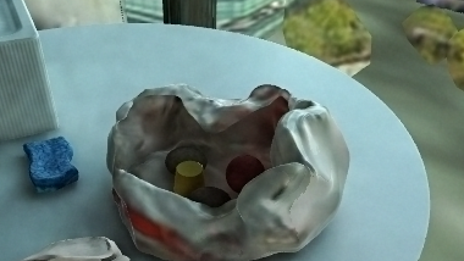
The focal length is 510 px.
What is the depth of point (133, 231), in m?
0.632
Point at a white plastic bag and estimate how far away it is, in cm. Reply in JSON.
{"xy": [292, 179], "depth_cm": 53.9}
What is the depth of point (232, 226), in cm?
60.9
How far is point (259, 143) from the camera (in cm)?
83.5
